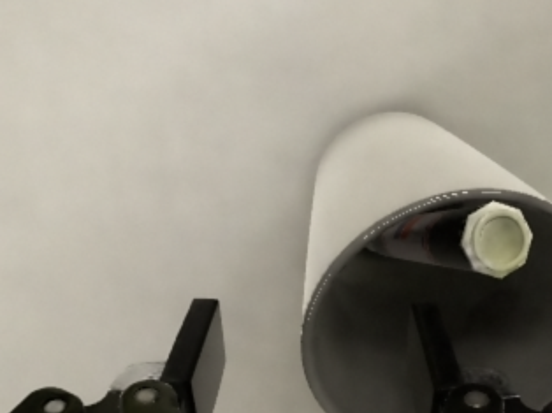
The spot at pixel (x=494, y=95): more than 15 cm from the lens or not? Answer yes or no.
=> Yes
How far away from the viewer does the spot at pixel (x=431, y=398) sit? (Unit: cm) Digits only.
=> 11.4
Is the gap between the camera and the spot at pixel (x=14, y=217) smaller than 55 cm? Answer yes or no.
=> Yes
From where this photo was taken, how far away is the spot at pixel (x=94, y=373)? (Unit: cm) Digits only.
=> 30.3
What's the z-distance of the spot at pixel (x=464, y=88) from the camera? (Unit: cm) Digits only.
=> 24.0
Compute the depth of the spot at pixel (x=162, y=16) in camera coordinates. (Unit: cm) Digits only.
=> 23.4
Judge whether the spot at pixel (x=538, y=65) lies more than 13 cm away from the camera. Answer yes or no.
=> Yes
